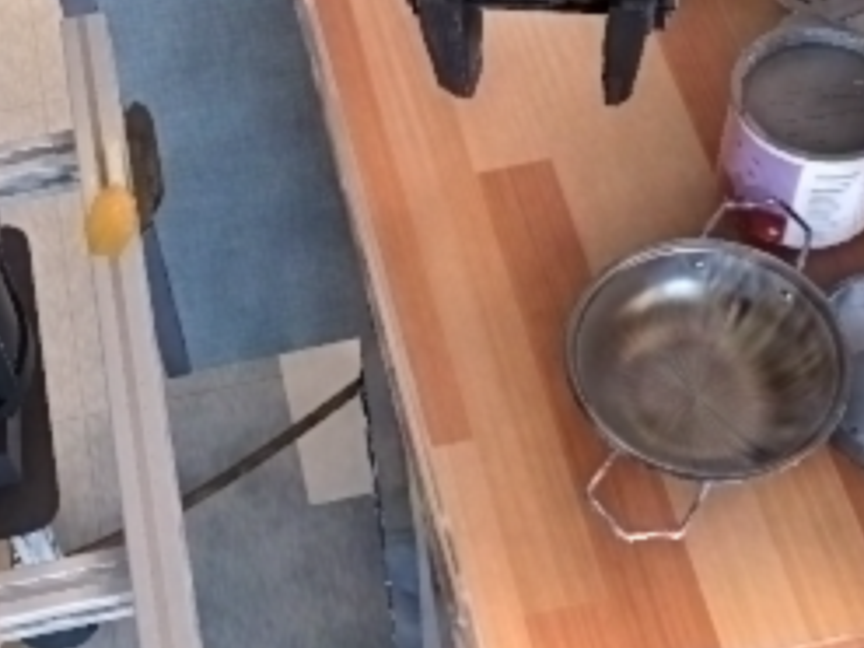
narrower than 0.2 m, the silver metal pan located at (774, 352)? Yes
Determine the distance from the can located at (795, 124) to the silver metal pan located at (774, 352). A straight line from the can located at (795, 124) to the silver metal pan located at (774, 352) would be 0.082 m long.
